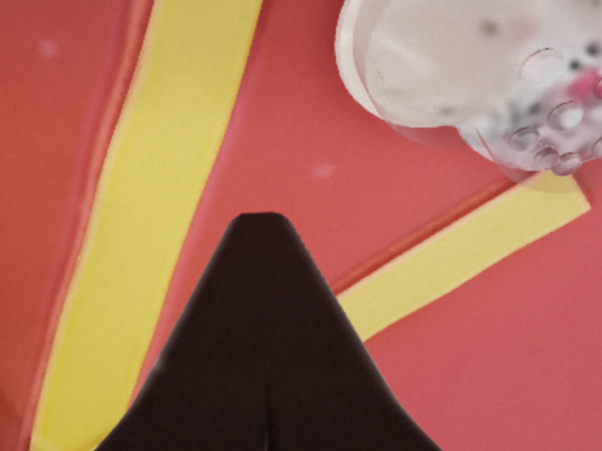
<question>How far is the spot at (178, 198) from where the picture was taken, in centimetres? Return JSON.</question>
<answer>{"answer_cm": 21.9}</answer>
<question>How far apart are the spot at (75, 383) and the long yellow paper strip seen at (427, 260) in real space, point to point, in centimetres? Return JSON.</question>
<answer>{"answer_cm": 8.1}</answer>
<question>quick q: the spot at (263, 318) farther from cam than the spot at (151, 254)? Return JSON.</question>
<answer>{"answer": false}</answer>
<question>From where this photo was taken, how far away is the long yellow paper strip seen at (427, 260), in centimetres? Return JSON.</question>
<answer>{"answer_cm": 24.7}</answer>
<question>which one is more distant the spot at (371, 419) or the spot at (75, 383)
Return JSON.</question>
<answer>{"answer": "spot at (75, 383)"}</answer>
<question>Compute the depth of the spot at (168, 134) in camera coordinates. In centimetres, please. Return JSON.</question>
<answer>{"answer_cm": 20.8}</answer>
